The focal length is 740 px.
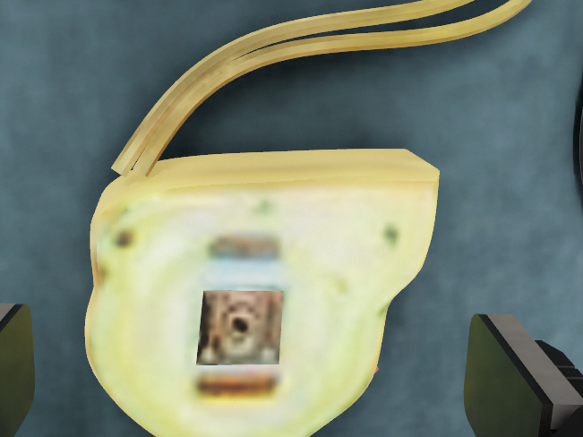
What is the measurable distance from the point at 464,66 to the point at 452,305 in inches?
2.56

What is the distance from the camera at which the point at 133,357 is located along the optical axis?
160 millimetres

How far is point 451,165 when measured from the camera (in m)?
0.198

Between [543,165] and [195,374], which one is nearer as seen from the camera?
[195,374]

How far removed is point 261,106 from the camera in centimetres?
18.5

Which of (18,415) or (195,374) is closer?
(18,415)

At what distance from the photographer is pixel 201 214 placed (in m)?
0.154

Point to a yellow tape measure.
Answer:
[218, 286]

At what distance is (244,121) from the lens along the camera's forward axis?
18.6cm

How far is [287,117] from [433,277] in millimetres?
60

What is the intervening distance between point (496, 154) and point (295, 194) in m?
0.069

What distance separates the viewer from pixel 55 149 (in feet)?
0.589

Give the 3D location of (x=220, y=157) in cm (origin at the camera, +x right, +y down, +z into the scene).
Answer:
(-1.7, -1.5, 17.7)

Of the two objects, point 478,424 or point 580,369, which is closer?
point 478,424

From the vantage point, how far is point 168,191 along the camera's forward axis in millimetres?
153

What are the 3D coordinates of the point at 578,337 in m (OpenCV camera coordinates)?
(0.082, 0.034, 0.218)

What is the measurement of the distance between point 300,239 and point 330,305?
0.017 meters

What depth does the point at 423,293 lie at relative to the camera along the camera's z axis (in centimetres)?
20.6
